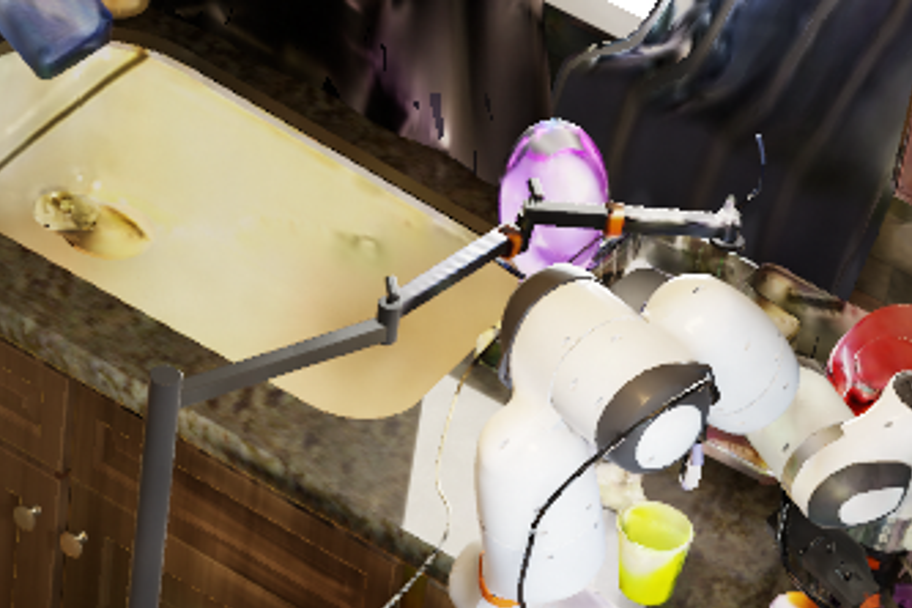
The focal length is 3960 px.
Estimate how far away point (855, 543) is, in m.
3.860
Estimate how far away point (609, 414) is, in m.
3.376
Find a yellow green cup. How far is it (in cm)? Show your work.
Position in the image: (644, 560)
Endpoints: (654, 501), (654, 605)
Span in pixels = 605 − 501 = 104 px
Physical span ≈ 10.8 cm
Depth = focal length × physical span / span in pixels = 3960 × 10.8 / 104 = 411.2 cm
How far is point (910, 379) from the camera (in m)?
3.778
